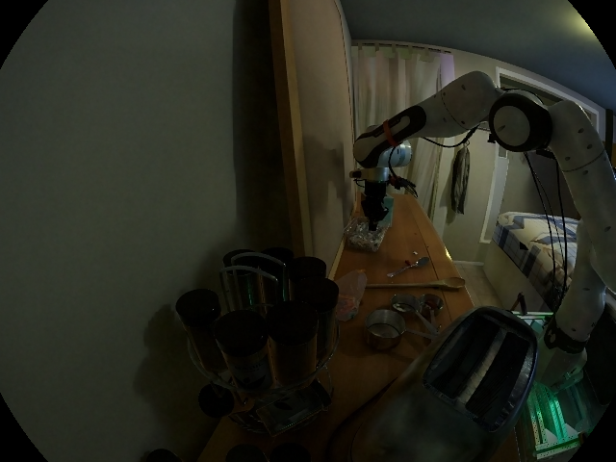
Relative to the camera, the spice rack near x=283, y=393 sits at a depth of 326 millimetres.
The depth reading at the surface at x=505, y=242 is 1652 millimetres.
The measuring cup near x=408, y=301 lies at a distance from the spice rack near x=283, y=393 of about 359 millimetres.
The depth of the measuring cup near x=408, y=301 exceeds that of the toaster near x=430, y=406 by 387 millimetres.
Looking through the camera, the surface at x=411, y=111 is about 446 millimetres away.
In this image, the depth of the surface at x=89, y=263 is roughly 133 millimetres.
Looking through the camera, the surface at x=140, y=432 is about 152 millimetres away.
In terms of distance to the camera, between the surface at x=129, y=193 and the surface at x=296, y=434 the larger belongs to the surface at x=296, y=434.
